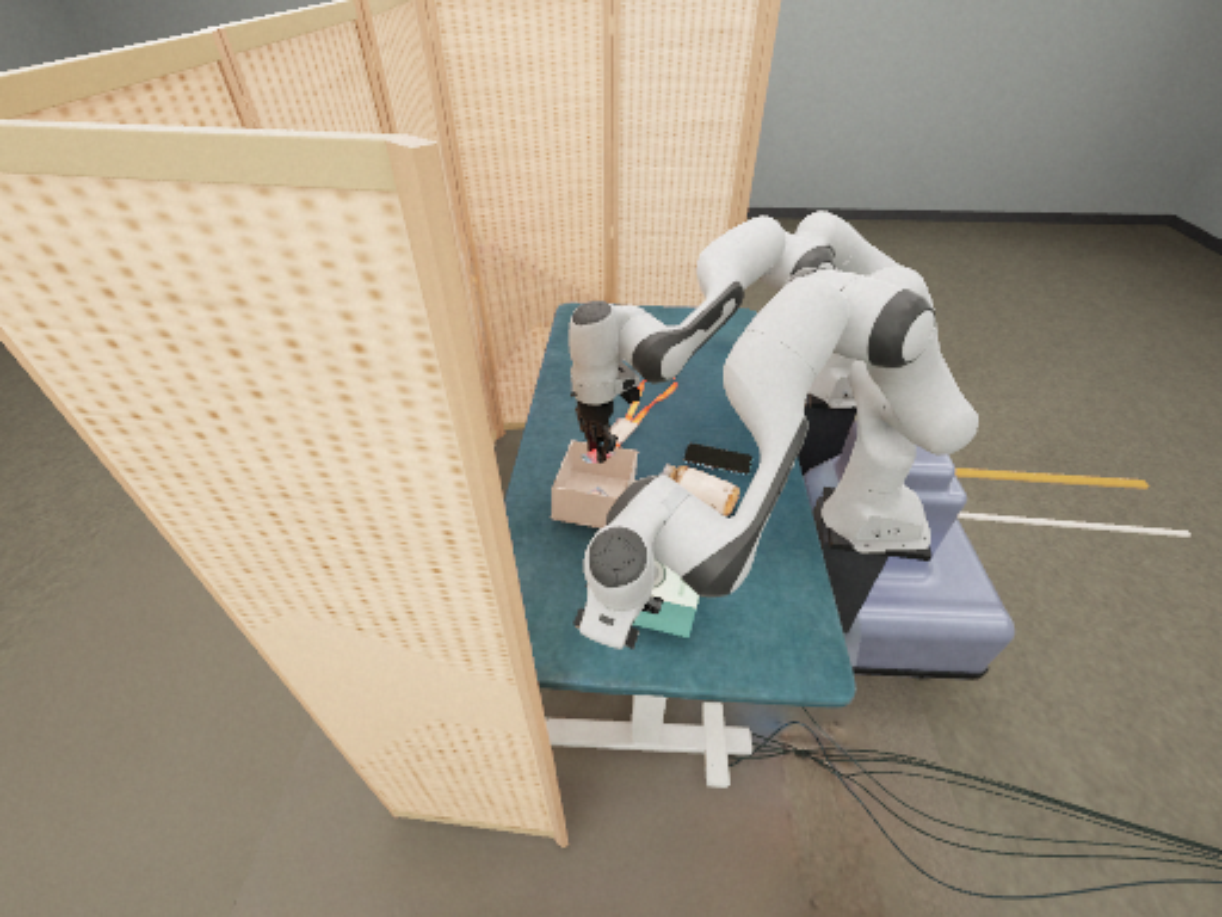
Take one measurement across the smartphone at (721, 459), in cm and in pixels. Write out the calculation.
Physical size ~ 16.5 cm
Edge pixels: (685, 452), (751, 465)
Apparent size = sqrt((751 - 685)**2 + (465 - 452)**2) = 67 px
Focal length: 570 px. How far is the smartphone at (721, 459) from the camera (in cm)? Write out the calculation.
Distance from the camera = focal length * physical size / apparent size = 570 * 16.5 / 67 = 140.4 cm
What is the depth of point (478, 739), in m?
1.053
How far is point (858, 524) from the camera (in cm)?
118.0
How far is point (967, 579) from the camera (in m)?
1.586
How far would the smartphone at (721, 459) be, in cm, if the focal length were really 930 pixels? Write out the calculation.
Distance from the camera = focal length * physical size / apparent size = 930 * 16.5 / 67 = 229.0 cm
